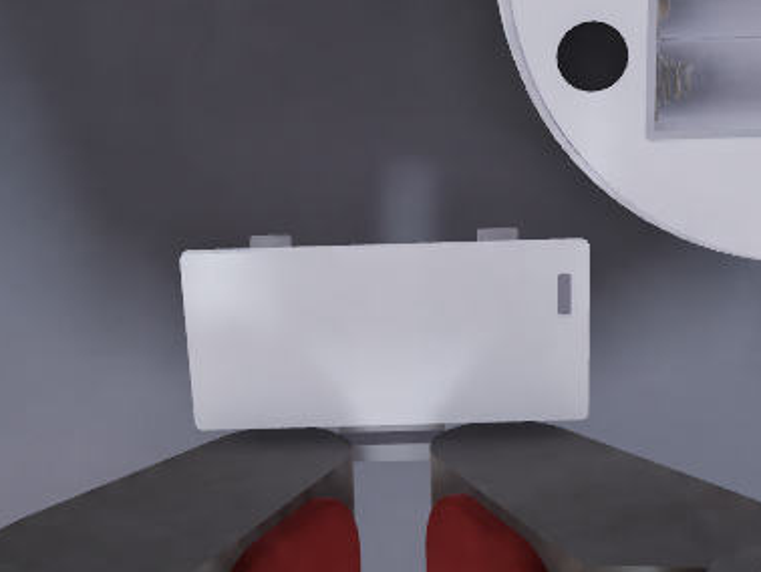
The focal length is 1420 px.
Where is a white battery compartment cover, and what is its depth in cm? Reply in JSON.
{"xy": [375, 331], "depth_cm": 17.7}
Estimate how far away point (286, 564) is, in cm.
15.5
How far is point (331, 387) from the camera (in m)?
0.18
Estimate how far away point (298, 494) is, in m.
0.16
